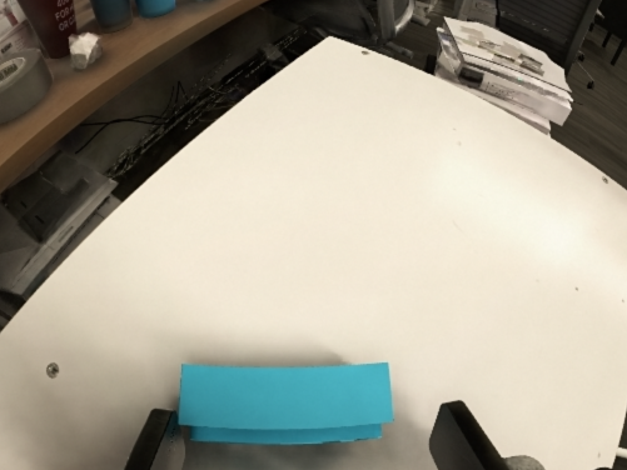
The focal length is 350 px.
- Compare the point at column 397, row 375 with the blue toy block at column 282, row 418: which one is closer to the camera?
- It's the blue toy block at column 282, row 418.
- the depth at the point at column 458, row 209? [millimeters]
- Somewhere near 179 millimeters.
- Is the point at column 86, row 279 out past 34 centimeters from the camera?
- no
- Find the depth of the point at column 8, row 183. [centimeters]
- About 28.1 centimeters from the camera.
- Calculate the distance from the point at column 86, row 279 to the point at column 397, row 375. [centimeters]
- ~14.4 centimeters
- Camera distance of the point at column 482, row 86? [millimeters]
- I'd say 636 millimeters.
